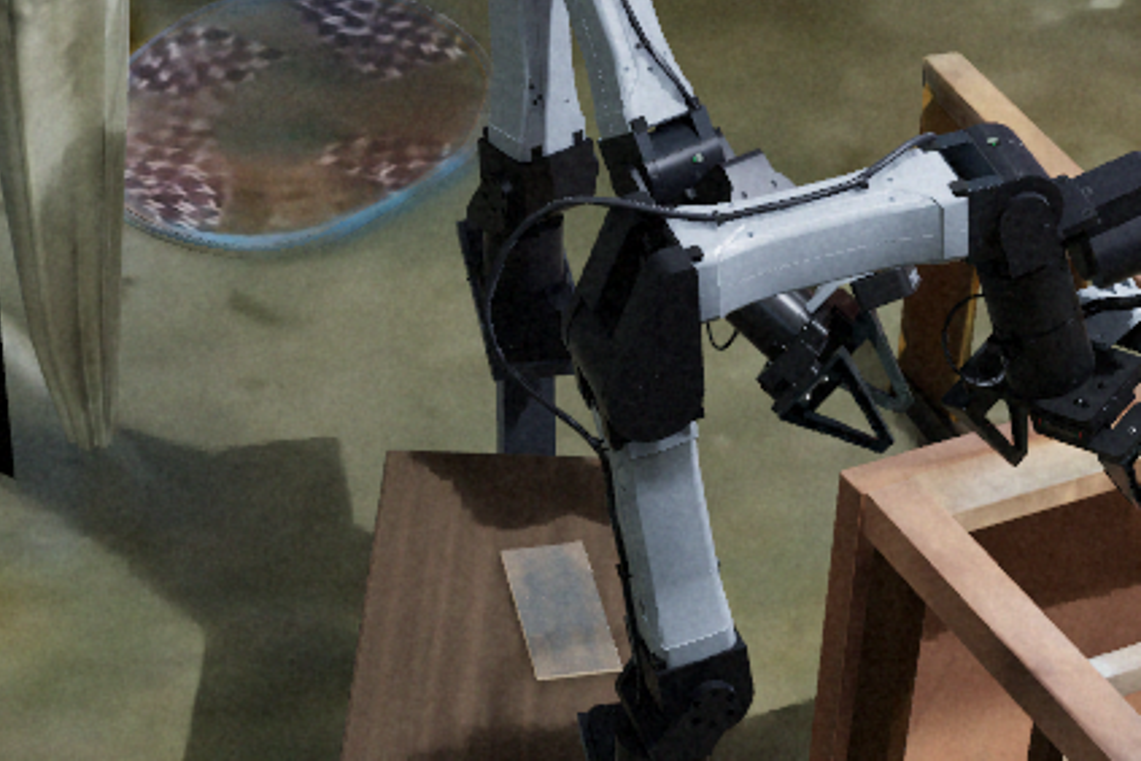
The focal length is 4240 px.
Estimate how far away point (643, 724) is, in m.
2.788
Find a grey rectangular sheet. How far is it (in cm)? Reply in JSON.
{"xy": [540, 578], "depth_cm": 318.5}
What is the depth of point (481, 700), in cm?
307.9
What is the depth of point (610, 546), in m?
3.222
